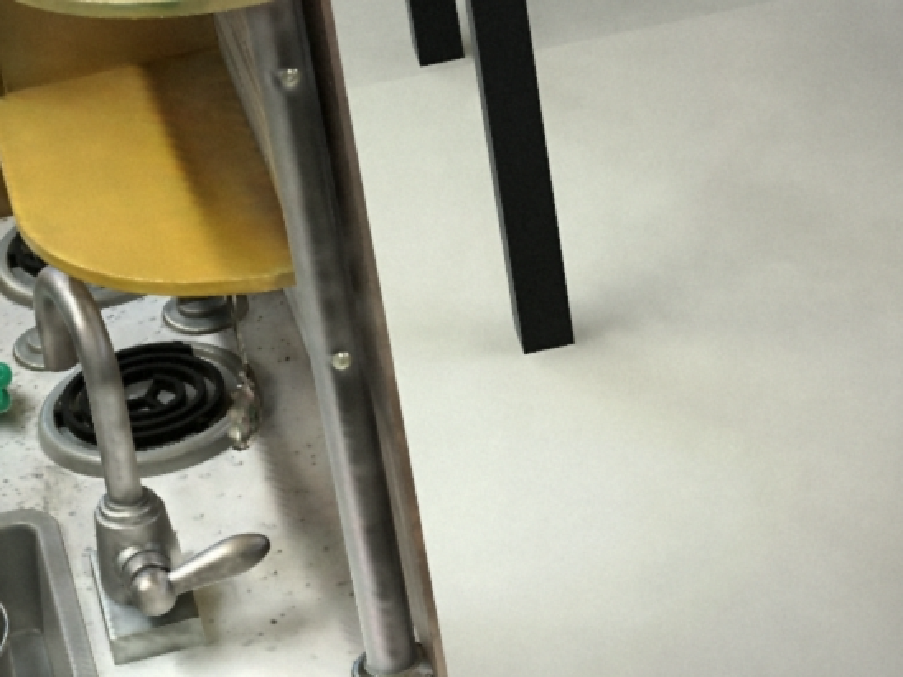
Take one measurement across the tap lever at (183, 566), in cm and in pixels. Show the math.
Actual span ≈ 7.1 cm
Edges: (130, 594), (249, 533)
Span in the image = √((249 - 130)² + (594 - 533)²) = 134 px
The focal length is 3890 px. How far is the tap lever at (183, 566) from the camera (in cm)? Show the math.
Depth = focal length × actual span / span in the image = 3890 × 7.1 / 134 = 206.1 cm
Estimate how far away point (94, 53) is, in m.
2.143
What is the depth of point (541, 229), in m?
3.306
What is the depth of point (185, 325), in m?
2.380
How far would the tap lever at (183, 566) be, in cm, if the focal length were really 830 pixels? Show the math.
Depth = focal length × actual span / span in the image = 830 × 7.1 / 134 = 44.0 cm
